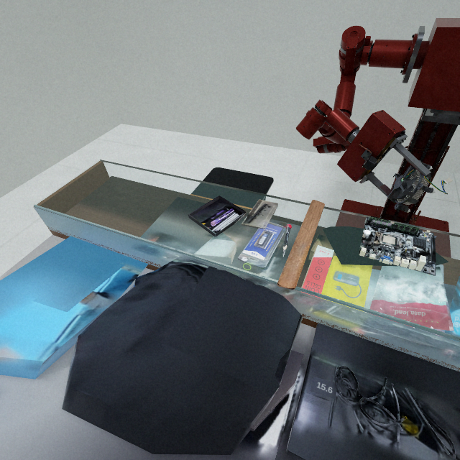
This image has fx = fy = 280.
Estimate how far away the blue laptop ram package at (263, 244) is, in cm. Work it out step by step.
Real size ≈ 8.1 cm
Endpoints: (251, 238), (274, 250)
Apparent size = √((274 - 251)² + (250 - 238)²) = 26 px
Distance = focal length · real size / apparent size = 280 · 8.1 / 26 = 87.2 cm
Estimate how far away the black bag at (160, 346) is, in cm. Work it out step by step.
Real size ≈ 47.5 cm
Endpoints: (98, 316), (270, 400)
Apparent size = √((270 - 98)² + (400 - 316)²) = 191 px
Distance = focal length · real size / apparent size = 280 · 47.5 / 191 = 69.6 cm
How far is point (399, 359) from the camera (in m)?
0.680
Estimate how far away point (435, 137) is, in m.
1.233
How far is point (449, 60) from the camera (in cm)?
84.4
